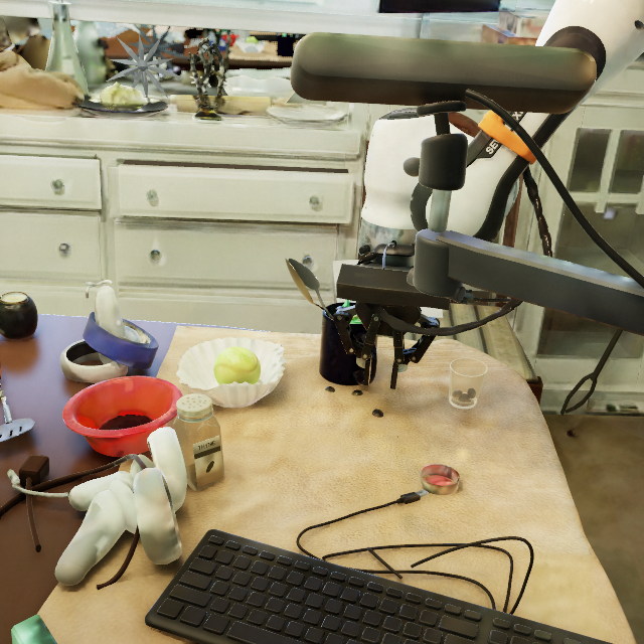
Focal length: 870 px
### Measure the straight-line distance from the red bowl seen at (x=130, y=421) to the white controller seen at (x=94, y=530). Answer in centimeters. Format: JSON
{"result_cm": 26.2}

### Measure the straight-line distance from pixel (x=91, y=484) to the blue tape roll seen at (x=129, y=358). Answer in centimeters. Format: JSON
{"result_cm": 29.5}

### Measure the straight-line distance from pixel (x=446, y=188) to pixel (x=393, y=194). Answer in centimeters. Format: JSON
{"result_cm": 49.8}

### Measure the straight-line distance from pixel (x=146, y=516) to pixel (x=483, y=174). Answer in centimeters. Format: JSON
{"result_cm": 47.0}

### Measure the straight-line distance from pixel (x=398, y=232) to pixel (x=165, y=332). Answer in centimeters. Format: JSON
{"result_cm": 50.1}

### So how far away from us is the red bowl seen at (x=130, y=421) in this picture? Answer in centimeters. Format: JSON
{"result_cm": 109.6}

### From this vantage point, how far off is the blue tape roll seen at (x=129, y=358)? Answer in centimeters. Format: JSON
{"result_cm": 118.8}

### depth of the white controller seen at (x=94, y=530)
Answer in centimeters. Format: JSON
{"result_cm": 84.7}

